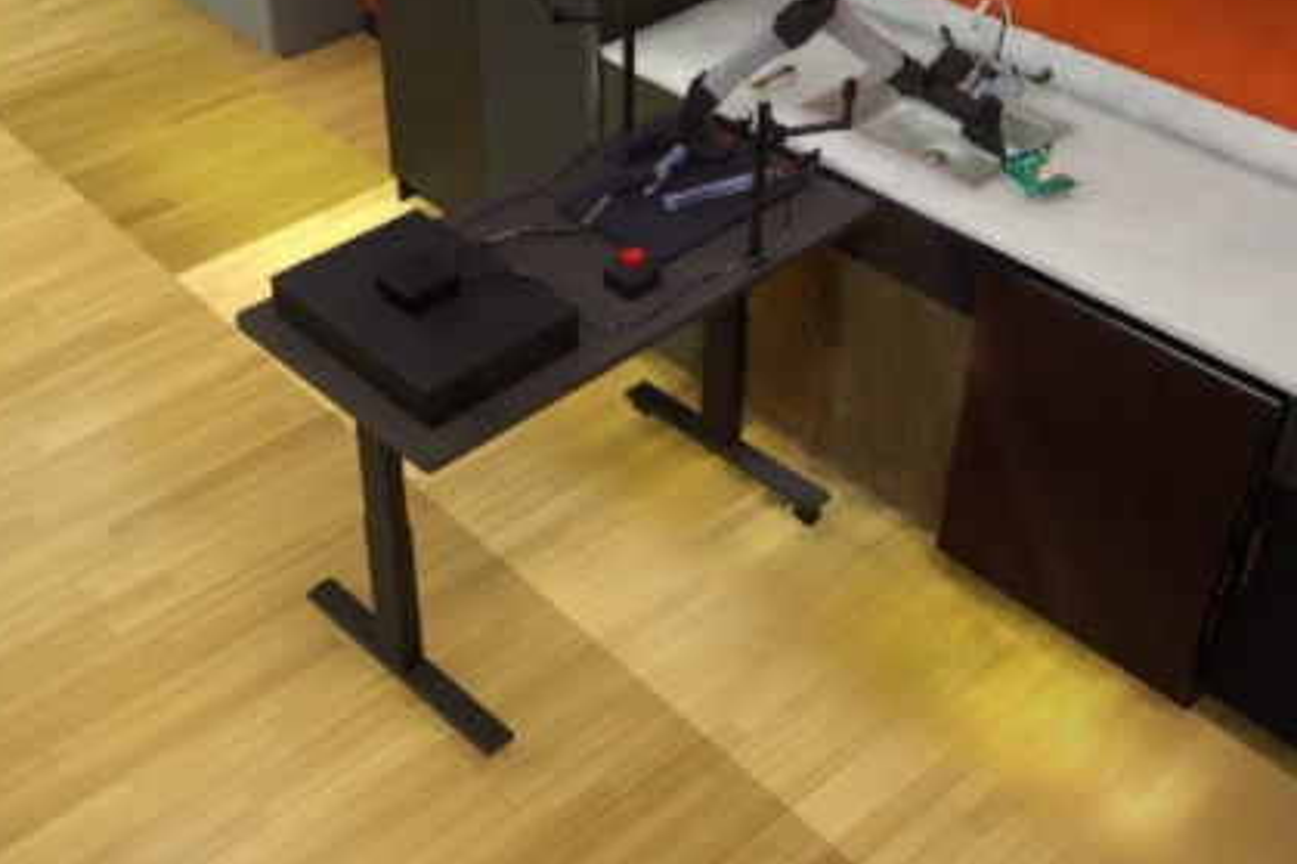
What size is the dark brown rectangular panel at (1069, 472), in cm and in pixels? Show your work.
True span ≈ 60.4 cm
Edges: (956, 416), (1231, 554)
Span in the image = √((1231 - 956)² + (554 - 416)²) = 308 px
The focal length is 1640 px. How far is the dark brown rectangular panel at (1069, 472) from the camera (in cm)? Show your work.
Depth = focal length × true span / span in the image = 1640 × 60.4 / 308 = 321.6 cm
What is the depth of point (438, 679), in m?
3.393
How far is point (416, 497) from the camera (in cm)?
395.3
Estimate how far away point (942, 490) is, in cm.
365.4
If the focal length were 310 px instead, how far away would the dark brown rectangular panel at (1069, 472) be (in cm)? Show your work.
Depth = focal length × true span / span in the image = 310 × 60.4 / 308 = 60.8 cm
